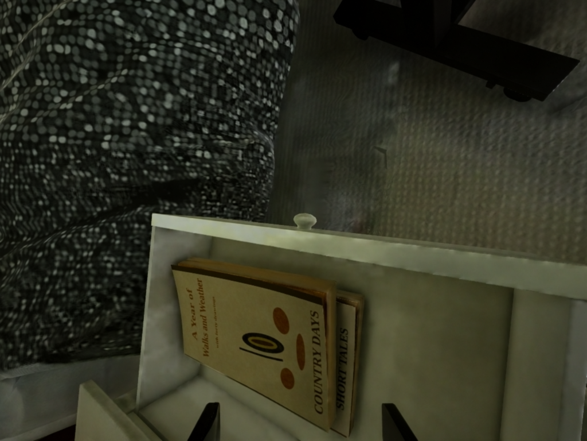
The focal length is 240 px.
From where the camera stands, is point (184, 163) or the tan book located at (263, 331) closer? The tan book located at (263, 331), I think.
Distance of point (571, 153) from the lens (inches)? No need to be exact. Maybe 21 inches.
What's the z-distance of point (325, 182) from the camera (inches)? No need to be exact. It's about 34 inches away.
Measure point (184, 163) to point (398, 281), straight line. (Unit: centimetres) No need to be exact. Best guess: 27 centimetres.
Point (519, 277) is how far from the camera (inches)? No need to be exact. Around 4 inches.
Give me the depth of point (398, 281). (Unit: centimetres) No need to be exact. 18 centimetres or so.
